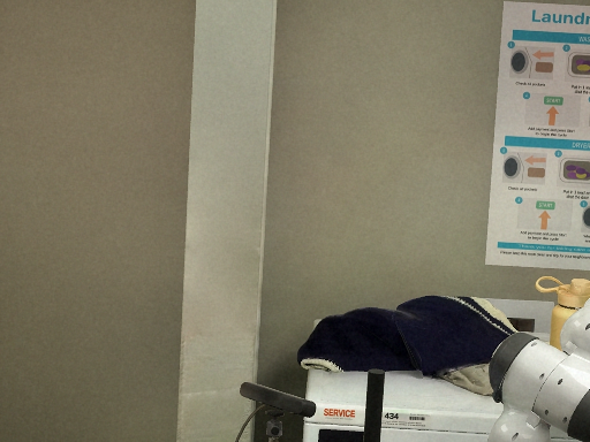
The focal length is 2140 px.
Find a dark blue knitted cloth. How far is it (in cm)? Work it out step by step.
Position in the image: (355, 340)
Edges: (407, 300), (407, 370)
Size in pixels = 370 - 300 = 70 px
True size ≈ 14.7 cm
Distance = focal length * true size / size in pixels = 2140 * 14.7 / 70 = 449.4 cm
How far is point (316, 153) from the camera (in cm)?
486.9
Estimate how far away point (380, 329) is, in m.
4.410
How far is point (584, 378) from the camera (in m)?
3.347
